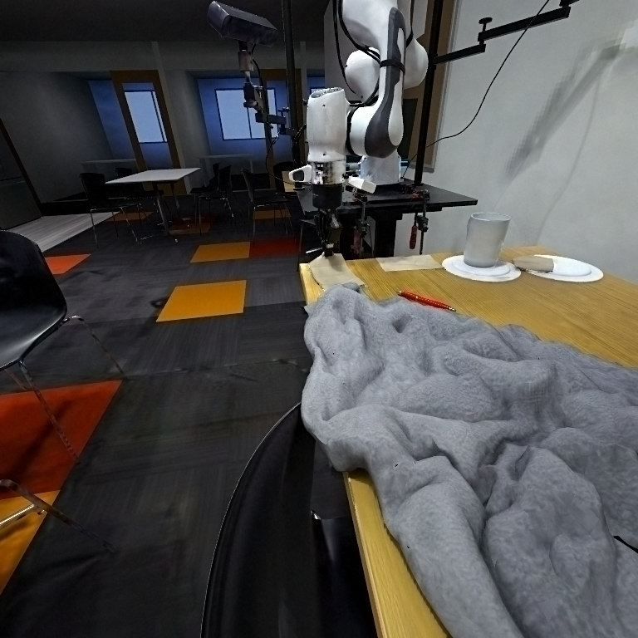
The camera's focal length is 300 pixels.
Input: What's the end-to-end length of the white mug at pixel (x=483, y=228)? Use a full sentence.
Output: At its longest, the white mug at pixel (x=483, y=228) measures roughly 146 millimeters.
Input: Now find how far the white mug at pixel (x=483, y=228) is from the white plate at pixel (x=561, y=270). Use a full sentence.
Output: The 3D distance between the white plate at pixel (x=561, y=270) and the white mug at pixel (x=483, y=228) comes to 228 millimeters.
